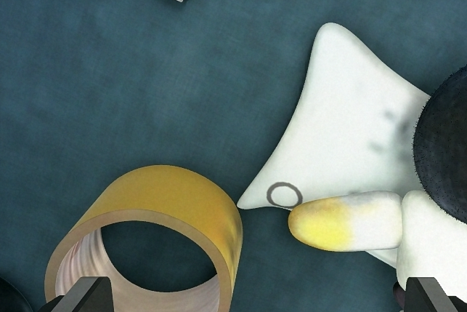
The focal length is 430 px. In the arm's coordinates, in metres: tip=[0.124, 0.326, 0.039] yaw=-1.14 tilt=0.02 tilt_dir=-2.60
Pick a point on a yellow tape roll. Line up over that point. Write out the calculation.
Yellow tape roll: pixel (200, 204)
Going straight down, the gripper lands at: (267, 180)
Gap right in the image ≈ -0.033 m
Gap up in the image ≈ -0.007 m
Image right, in the arm's axes = (cos(yaw), sin(yaw)) = (cos(-1.14), sin(-1.14)) = (0.418, -0.909)
Image up, in the arm's axes = (-sin(yaw), cos(yaw)) = (0.909, 0.418)
Move = gap right × image right + gap up × image up = -0.033 × (0.418, -0.909) + (-0.007) × (0.909, 0.418) = (-0.020, 0.027) m
Target = tip + move = (0.124, 0.326) + (-0.020, 0.027) = (0.104, 0.353) m
Length of the move = √((-0.020)² + 0.027²) = 0.034 m
Lined up already (within 0.02 m)? 0.034 ≥ 0.02, so no
